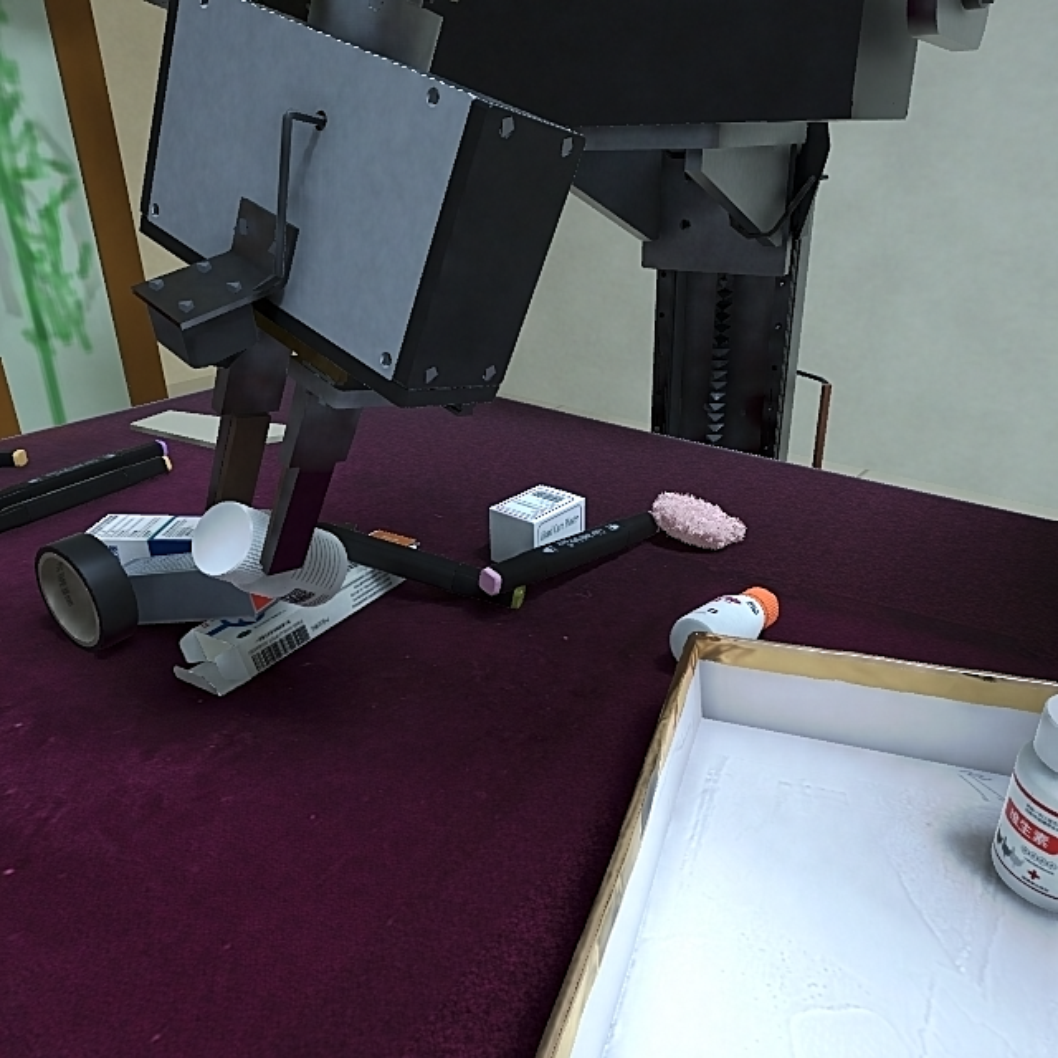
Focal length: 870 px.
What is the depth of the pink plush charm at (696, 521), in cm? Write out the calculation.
Physical size ≈ 5.7 cm
Edge pixels: (653, 505), (741, 538)
Size in the image = √((741 − 653)² + (538 − 505)²) = 94 px
Distance from the camera = focal length × physical size / size in the image = 870 × 5.7 / 94 = 52.8 cm
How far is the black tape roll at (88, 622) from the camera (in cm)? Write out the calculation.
Physical size ≈ 5.6 cm
Edge pixels: (60, 539), (113, 644)
Size in the image = √((113 − 60)² + (644 − 539)²) = 118 px
Distance from the camera = focal length × physical size / size in the image = 870 × 5.6 / 118 = 41.3 cm
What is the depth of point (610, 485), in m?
0.621
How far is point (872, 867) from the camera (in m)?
0.293
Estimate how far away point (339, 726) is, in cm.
37.3
